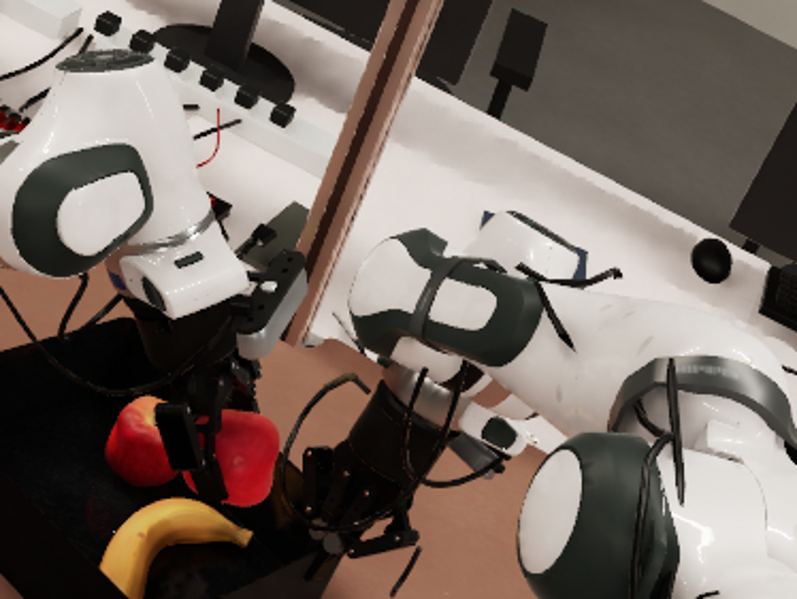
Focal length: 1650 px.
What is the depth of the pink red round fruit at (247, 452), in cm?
133.7
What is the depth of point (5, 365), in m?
1.444
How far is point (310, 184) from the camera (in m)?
2.077
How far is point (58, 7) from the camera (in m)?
2.100
